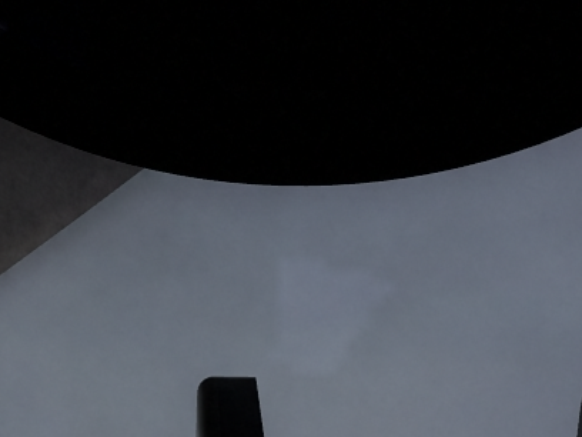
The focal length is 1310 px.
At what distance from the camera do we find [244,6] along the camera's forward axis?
0.212 meters

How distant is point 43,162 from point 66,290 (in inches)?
1.03

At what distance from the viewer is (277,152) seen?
7.21 inches

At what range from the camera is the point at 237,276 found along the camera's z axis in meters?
0.248

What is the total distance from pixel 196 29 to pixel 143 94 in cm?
2.5

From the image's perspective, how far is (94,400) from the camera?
0.830ft

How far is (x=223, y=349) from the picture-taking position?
25.2 cm

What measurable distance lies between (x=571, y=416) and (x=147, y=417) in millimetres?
82

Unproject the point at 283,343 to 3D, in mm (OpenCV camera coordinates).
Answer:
(-2, 24, 253)

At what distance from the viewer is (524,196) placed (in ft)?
0.814

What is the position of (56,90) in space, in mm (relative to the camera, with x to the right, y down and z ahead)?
(-32, -18, 178)

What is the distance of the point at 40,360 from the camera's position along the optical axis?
0.250 metres

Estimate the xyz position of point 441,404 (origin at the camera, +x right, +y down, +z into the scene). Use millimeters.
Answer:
(29, 36, 259)

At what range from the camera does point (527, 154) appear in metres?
0.246

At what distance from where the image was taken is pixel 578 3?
0.637 feet
